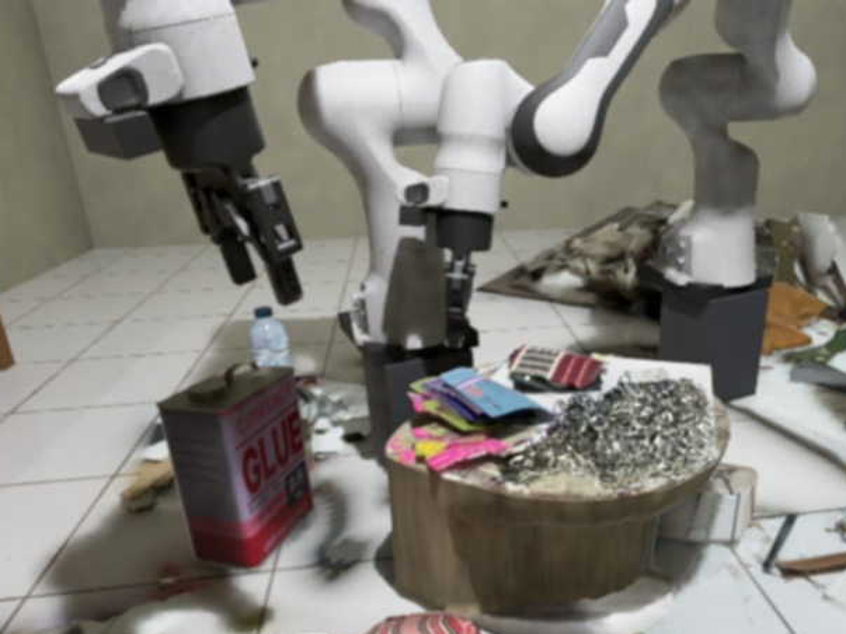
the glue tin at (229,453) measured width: 18 centimeters
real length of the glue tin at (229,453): 26 centimeters
